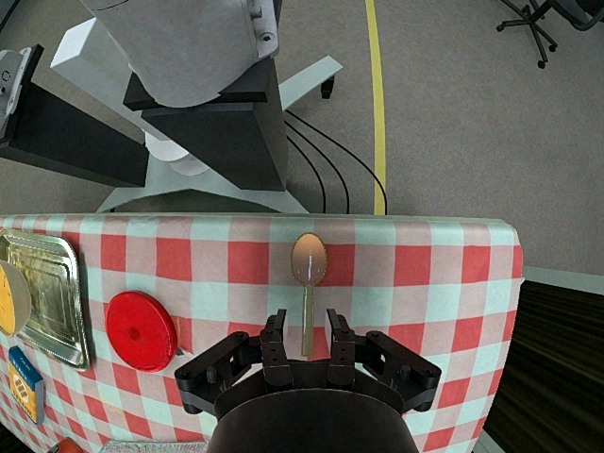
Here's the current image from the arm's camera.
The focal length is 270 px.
The direct distance between the white wire mesh basket near <162, 444> and the red round lid near <140, 328> works out to 7.3 inches.
When the surface at <35, 138> and the cream-white bowl near <24, 297> are compared by distance to the camera, the closer is the cream-white bowl near <24, 297>.
From the viewpoint of this photo, the red round lid near <140, 328> is 9.2 inches away.
The spoon near <306, 261> lies at a distance from the cream-white bowl near <24, 297> of about 15.7 inches.
